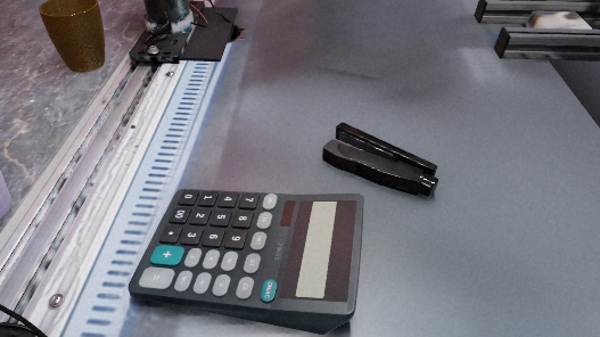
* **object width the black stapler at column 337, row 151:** 4.0 centimeters.
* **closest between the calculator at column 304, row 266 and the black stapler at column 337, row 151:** The calculator.
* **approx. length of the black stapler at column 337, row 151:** 10.8 centimeters.
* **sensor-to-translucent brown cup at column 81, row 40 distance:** 55.2 centimeters.
